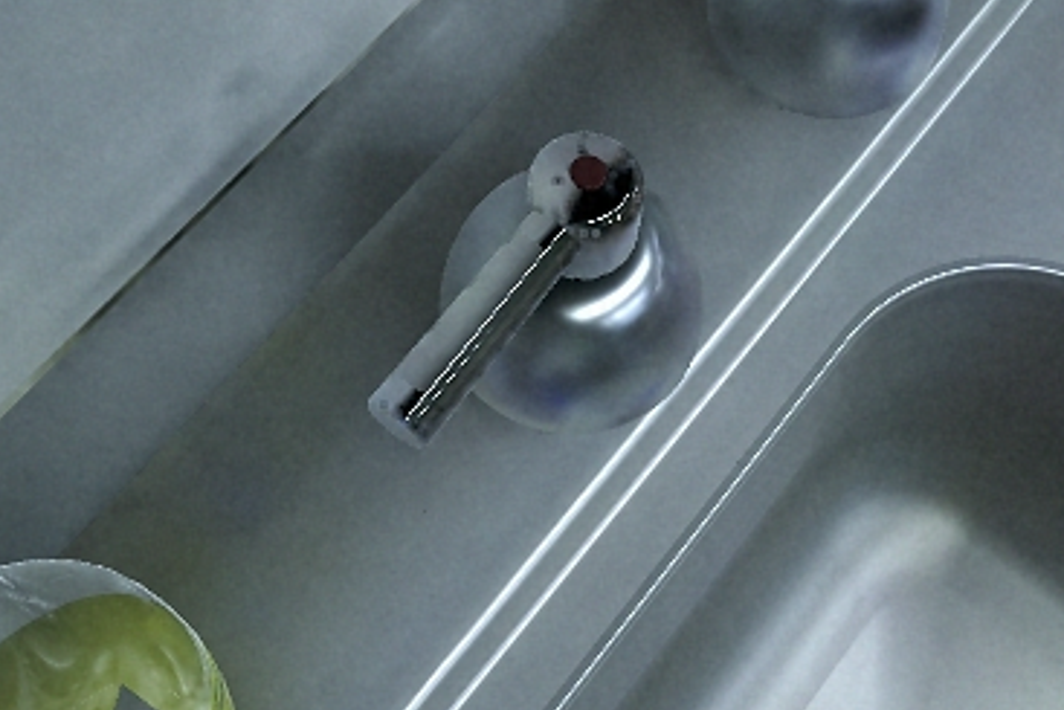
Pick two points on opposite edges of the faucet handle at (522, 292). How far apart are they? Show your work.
Physical span ~ 6.9 cm
Edges: (417, 445), (623, 146)
Span in the image = sqrt((623 - 417)**2 + (445 - 146)**2) = 363 px
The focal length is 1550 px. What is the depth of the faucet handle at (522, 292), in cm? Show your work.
Distance = focal length * physical span / span in the image = 1550 * 6.9 / 363 = 29.5 cm
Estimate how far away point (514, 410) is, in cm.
33.4
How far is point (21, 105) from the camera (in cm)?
26.7
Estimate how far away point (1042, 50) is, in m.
0.399
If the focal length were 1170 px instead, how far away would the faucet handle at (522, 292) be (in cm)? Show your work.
Distance = focal length * physical span / span in the image = 1170 * 6.9 / 363 = 22.2 cm
